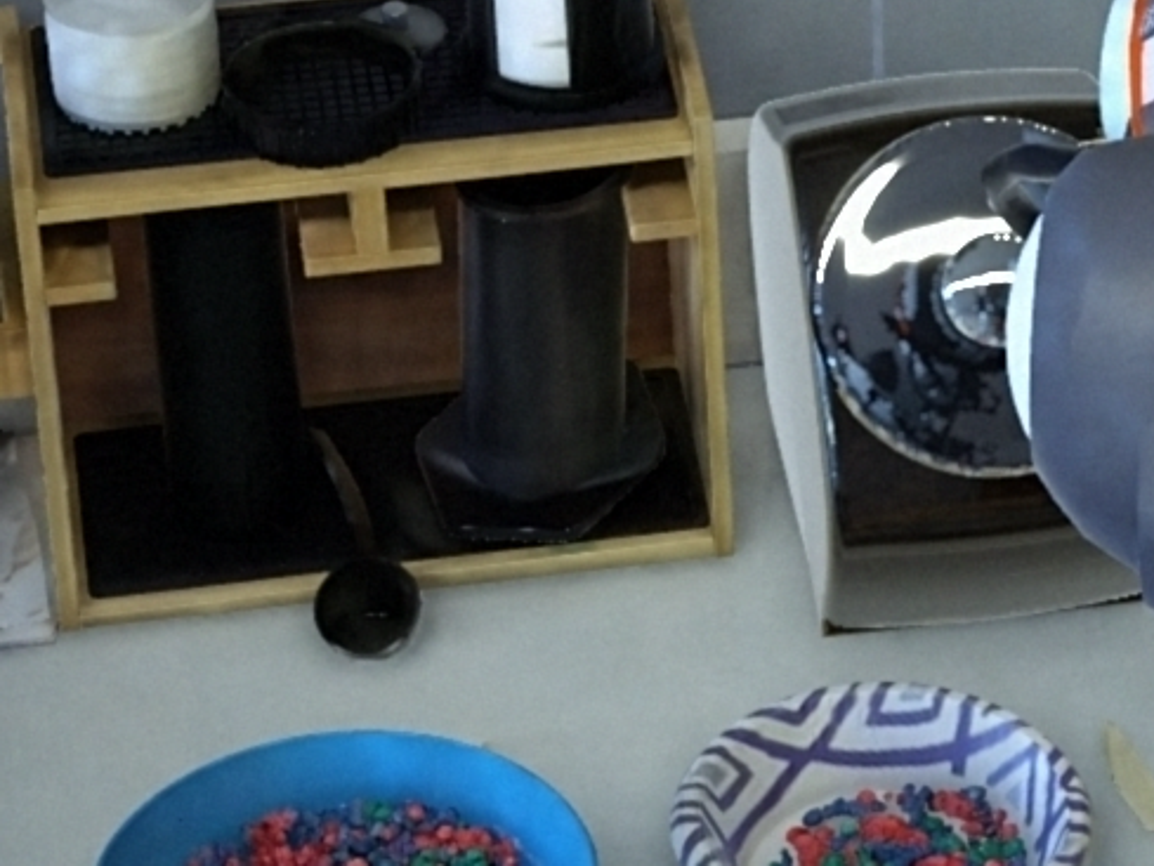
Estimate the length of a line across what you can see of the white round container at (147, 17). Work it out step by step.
True size ≈ 6.1 cm
Edges: (49, 47), (216, 30)
Size in pixels = √((216 − 49)² + (47 − 30)²) = 168 px
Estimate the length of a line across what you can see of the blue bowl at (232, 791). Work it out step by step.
True size ≈ 14.2 cm
Edges: (153, 797), (561, 797)
Size in pixels = 561 − 153 = 408 px
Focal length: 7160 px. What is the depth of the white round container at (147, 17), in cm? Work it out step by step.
Depth = focal length × true size / size in pixels = 7160 × 6.1 / 168 = 260.0 cm
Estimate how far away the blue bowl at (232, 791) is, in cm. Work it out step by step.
Depth = focal length × true size / size in pixels = 7160 × 14.2 / 408 = 249.2 cm
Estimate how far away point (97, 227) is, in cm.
262.7
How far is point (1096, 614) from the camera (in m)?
2.67
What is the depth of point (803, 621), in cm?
266.9
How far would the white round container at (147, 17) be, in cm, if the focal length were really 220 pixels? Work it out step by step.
Depth = focal length × true size / size in pixels = 220 × 6.1 / 168 = 8.0 cm
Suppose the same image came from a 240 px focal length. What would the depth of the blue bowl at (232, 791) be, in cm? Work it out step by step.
Depth = focal length × true size / size in pixels = 240 × 14.2 / 408 = 8.4 cm
